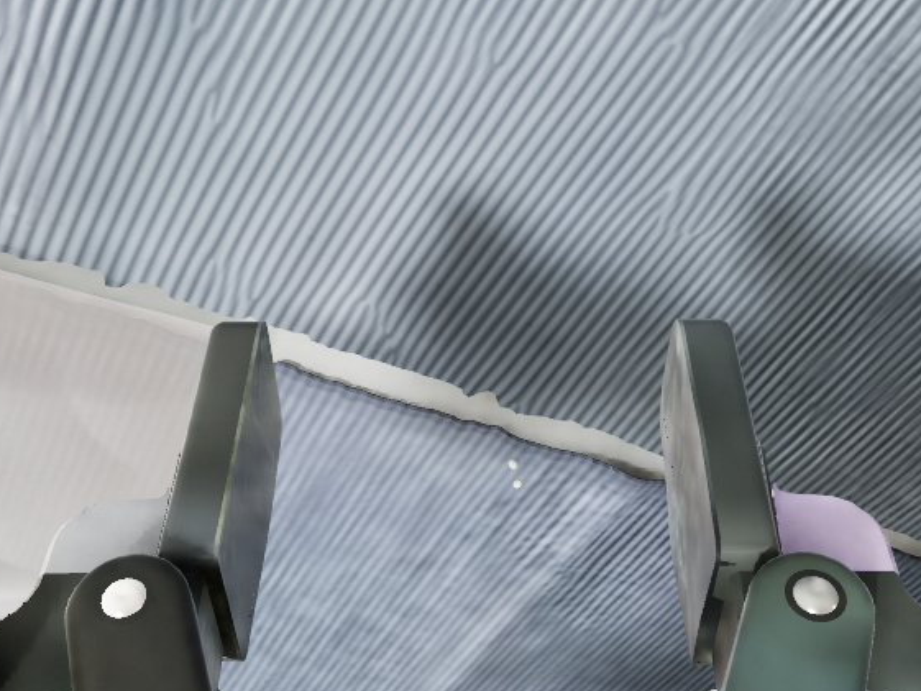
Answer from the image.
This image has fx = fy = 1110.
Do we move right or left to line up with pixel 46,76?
left
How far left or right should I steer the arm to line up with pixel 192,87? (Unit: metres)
0.049 meters to the left
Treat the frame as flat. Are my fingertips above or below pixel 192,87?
below
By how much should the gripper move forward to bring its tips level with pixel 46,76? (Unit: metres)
0.061 meters
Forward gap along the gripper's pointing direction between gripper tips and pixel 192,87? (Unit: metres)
0.062 meters
